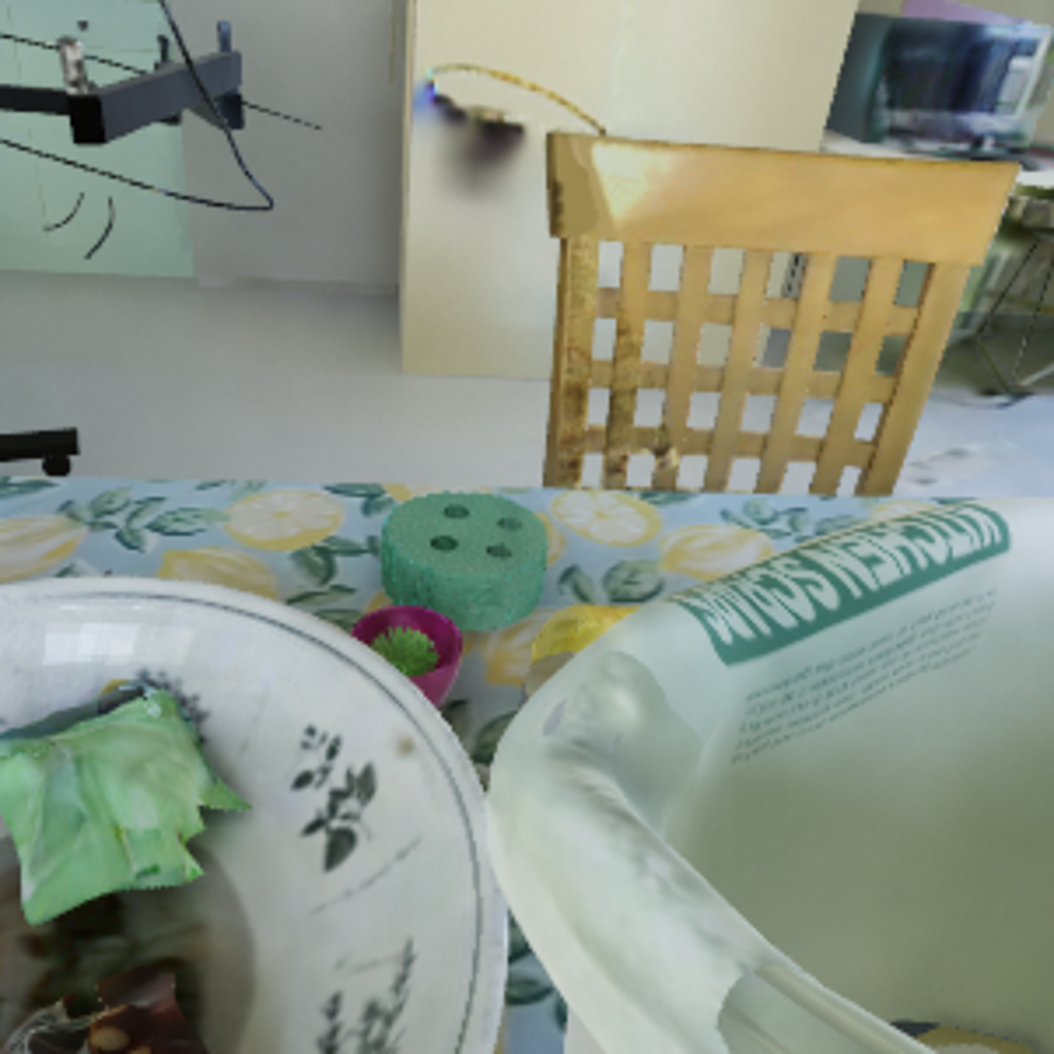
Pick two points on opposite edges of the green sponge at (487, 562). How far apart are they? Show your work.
Actual size ≈ 9.5 cm
Opposite edges: (381, 555), (545, 567)
Size in pixels = sqrt((545 - 381)^2 + (567 - 555)^2) = 164 px
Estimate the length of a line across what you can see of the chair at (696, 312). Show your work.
Actual size ≈ 37.1 cm
Opposite edges: (557, 309), (952, 320)
Size in pixels = sqrt((952 - 557)^2 + (320 - 309)^2) = 395 px
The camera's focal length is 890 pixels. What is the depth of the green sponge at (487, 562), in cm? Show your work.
Distance from the camera = focal length * actual size / size in pixels = 890 * 9.5 / 164 = 51.6 cm
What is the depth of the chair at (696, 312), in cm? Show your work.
Distance from the camera = focal length * actual size / size in pixels = 890 * 37.1 / 395 = 83.6 cm
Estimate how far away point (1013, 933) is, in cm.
30.6
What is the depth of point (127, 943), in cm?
33.2
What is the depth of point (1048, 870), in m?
0.293
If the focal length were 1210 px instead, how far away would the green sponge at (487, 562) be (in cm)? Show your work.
Distance from the camera = focal length * actual size / size in pixels = 1210 * 9.5 / 164 = 70.1 cm
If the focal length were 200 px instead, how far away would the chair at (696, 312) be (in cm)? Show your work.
Distance from the camera = focal length * actual size / size in pixels = 200 * 37.1 / 395 = 18.8 cm
